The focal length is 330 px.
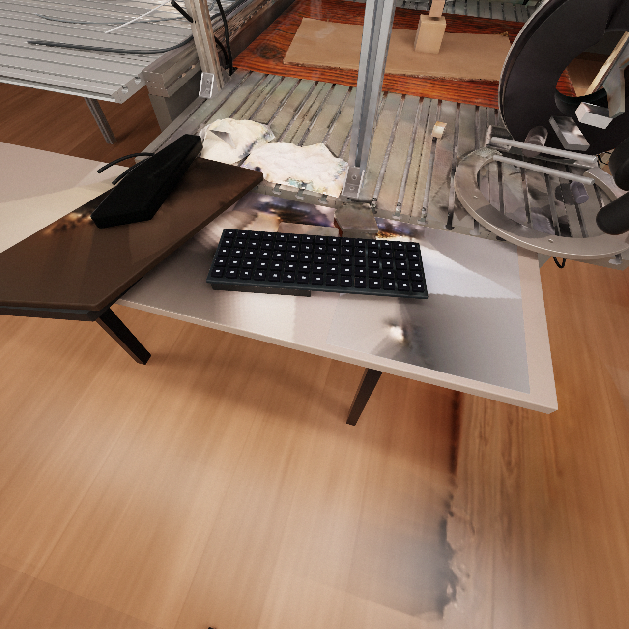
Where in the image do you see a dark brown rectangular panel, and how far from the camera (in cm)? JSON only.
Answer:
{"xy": [98, 269], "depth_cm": 41.3}

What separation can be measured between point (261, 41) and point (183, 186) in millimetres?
623

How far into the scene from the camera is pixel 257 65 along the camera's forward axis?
2.565 feet

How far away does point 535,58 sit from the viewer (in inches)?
18.57

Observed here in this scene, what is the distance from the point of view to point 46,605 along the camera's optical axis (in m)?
0.796

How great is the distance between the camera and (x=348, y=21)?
0.973 m

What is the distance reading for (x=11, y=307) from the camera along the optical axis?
38.9 centimetres

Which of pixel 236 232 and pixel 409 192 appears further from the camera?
pixel 409 192

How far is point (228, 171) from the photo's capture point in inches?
21.05

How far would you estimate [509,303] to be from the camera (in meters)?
0.438

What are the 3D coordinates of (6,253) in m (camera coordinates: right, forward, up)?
(-0.397, 0.422, 0.079)

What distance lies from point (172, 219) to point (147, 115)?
6.963 ft

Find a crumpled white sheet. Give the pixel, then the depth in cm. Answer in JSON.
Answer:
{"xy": [321, 174], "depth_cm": 55.3}

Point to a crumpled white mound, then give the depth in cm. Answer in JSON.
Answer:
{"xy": [229, 143], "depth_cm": 56.3}

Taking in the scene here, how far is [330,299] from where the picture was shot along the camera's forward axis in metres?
0.434

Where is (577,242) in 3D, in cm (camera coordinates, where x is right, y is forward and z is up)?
(37.8, 47.0, 10.4)

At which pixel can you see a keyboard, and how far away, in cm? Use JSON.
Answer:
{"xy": [280, 271], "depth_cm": 43.0}

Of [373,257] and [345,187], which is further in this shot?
[345,187]

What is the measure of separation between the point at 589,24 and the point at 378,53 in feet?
0.973

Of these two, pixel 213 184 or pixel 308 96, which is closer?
pixel 213 184

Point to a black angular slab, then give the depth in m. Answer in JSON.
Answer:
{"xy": [141, 187], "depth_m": 0.471}

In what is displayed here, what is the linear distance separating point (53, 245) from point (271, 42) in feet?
2.581
